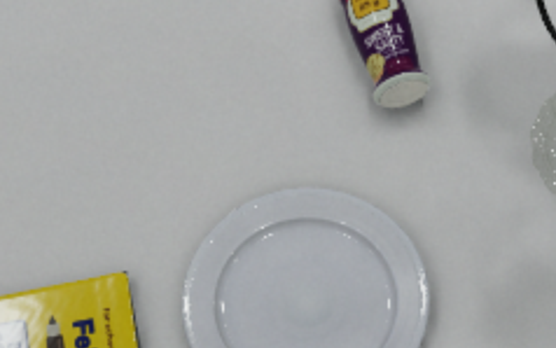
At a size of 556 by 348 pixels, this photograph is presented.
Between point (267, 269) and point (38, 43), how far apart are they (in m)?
0.29

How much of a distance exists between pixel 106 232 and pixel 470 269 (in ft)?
0.95

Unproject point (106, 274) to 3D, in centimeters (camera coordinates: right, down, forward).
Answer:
(-13.4, 7.8, 144.5)

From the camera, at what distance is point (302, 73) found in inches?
59.71

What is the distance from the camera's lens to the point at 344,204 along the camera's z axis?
1.45 meters

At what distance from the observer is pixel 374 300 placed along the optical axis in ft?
4.66

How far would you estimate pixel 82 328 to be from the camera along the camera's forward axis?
1406 millimetres

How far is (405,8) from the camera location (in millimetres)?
1499

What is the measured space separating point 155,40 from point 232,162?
0.13 m

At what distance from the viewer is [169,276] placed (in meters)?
1.44

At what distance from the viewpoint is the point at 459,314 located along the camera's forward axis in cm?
141.2

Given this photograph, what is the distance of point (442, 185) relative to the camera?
57.56 inches

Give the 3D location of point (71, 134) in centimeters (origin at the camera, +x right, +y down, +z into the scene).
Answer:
(-16.9, -3.2, 150.4)

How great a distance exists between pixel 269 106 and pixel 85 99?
0.15 metres
